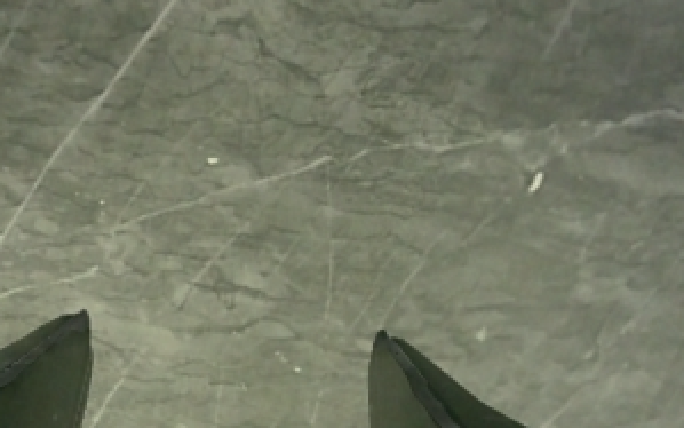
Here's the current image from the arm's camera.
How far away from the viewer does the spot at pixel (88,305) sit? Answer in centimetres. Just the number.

32.8

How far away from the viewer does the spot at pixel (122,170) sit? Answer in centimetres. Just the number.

31.7

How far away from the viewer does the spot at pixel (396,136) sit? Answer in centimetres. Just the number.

32.4

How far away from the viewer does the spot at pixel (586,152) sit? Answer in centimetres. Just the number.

33.2

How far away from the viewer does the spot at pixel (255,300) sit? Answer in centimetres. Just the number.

33.3

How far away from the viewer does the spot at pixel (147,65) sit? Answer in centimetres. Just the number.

31.0

